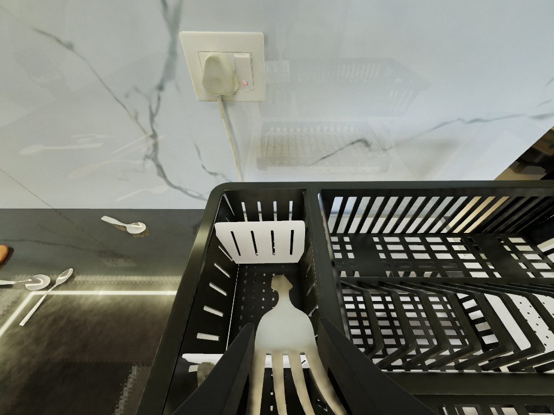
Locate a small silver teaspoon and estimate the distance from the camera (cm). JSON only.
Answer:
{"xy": [58, 281], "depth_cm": 41.9}

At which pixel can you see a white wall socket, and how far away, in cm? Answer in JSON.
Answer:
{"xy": [213, 49], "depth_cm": 27.8}

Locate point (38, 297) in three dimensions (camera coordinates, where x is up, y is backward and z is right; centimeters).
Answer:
(-19.0, -40.1, -50.3)

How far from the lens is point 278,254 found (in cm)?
22.6

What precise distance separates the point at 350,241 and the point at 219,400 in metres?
0.26

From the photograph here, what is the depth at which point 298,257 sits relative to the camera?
0.760 feet

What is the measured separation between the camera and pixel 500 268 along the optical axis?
0.25 metres

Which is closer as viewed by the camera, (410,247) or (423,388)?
(423,388)

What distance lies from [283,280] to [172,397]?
0.10 m

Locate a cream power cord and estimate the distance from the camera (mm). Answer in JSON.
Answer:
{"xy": [220, 107], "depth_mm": 322}

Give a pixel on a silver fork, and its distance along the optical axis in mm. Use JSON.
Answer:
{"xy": [288, 326], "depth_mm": 92}

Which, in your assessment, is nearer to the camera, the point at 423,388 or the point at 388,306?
the point at 423,388

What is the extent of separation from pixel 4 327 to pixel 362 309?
69.5 centimetres

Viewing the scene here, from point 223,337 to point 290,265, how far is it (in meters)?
0.11

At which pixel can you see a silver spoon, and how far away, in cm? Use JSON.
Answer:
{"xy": [35, 282], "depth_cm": 41.7}

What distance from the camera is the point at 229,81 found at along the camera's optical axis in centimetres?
28.8

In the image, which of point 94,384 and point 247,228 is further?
point 94,384

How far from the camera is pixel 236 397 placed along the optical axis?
0.04 m

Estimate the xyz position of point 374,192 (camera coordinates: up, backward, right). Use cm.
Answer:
(1.8, -22.9, 11.7)

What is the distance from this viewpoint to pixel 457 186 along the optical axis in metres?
0.23

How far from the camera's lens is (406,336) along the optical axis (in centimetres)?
14.5

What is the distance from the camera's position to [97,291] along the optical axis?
0.41 meters
